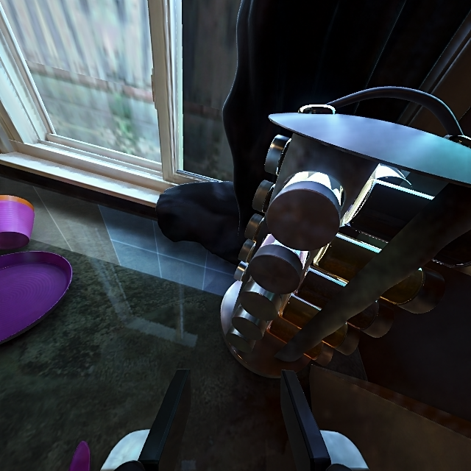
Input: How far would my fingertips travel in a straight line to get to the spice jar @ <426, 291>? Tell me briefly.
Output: 16.6 cm away.
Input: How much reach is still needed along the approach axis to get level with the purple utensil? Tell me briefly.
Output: 9.2 cm forward.
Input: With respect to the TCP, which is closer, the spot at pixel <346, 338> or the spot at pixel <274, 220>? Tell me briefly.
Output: the spot at pixel <274, 220>
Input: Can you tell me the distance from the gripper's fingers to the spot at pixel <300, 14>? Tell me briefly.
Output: About 31.9 cm.
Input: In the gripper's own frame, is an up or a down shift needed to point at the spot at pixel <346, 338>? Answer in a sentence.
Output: Move down.
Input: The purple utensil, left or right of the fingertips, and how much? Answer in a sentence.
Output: I'd say 17.2 cm to the left.
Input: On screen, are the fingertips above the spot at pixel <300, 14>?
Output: No.
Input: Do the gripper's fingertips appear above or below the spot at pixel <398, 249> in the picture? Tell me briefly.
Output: In the picture, the gripper's fingertips are below the spot at pixel <398, 249>.
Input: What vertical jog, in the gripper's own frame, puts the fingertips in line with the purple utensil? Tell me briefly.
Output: 17.0 cm down in the wrist view.
